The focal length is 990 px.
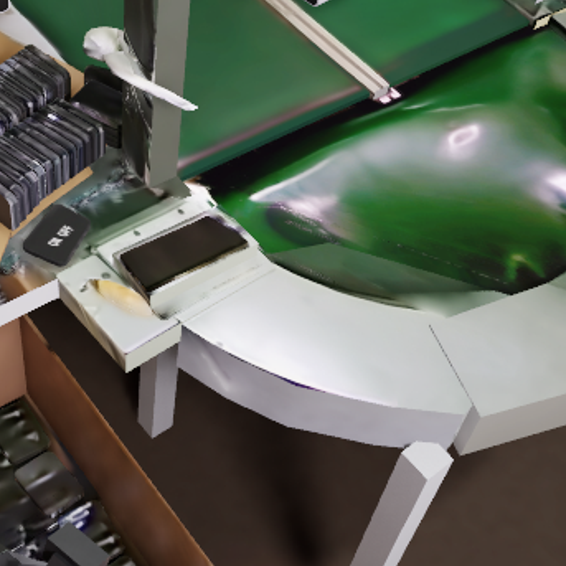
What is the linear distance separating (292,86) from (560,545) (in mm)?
1098

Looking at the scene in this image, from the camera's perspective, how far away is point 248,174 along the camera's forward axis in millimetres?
1488

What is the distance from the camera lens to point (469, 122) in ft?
5.37

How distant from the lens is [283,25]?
5.626 ft

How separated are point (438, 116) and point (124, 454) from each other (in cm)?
77.8

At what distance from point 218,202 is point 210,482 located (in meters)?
0.76

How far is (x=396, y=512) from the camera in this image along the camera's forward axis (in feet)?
4.49

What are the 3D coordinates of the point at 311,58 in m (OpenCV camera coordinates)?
(0.048, -0.381, 1.669)

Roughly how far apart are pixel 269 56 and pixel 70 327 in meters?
0.83

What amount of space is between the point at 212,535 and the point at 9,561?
1154mm

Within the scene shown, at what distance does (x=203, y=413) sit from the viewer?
82.39 inches

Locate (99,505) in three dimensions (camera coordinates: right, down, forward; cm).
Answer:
(-25.3, 31.0, 140.4)

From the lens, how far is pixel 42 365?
1.38m

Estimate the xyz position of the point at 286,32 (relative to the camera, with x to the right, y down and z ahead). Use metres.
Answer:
(0.007, -0.434, 1.705)

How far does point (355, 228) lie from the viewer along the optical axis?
144.8cm

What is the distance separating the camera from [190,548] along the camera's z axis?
1.19 m

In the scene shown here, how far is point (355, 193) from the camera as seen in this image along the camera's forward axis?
58.81 inches
